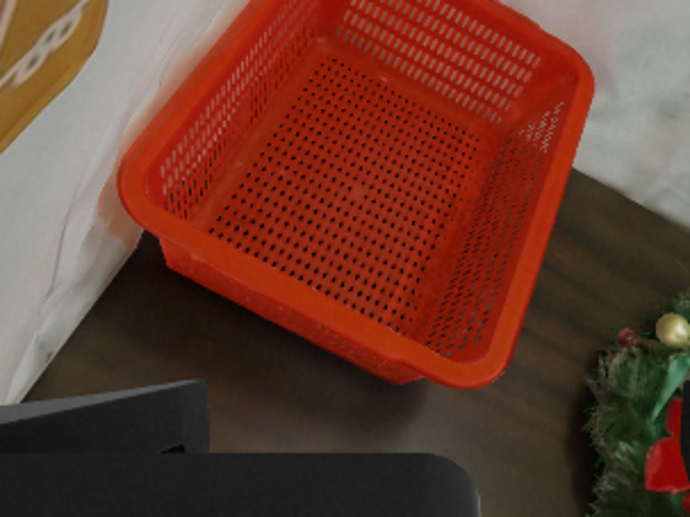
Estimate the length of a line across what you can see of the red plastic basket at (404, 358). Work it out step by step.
Actual size ≈ 25.8 cm
Edges: (200, 62), (547, 243)
Apparent size = √((547 - 200)² + (243 - 62)²) = 391 px
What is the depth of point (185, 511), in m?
0.083
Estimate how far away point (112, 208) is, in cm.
56.2
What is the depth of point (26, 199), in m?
0.339
